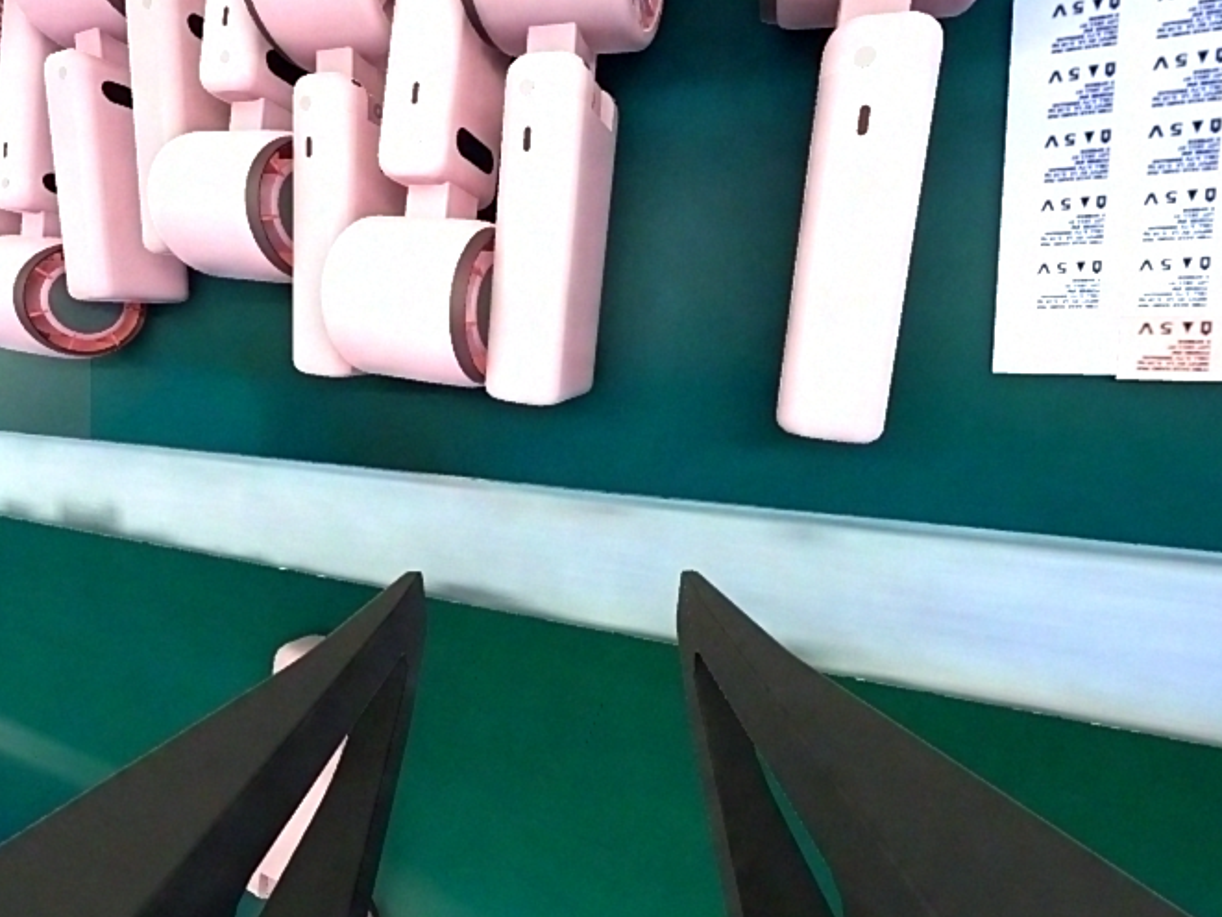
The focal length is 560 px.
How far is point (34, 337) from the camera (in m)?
0.265
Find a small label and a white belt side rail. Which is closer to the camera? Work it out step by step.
Small label: at (1185, 342), depth ≈ 15.9 cm
White belt side rail: at (531, 551), depth ≈ 23.5 cm
Depths: 15.9 < 23.5
Answer: small label
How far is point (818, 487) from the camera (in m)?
0.195
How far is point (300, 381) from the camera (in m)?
0.276
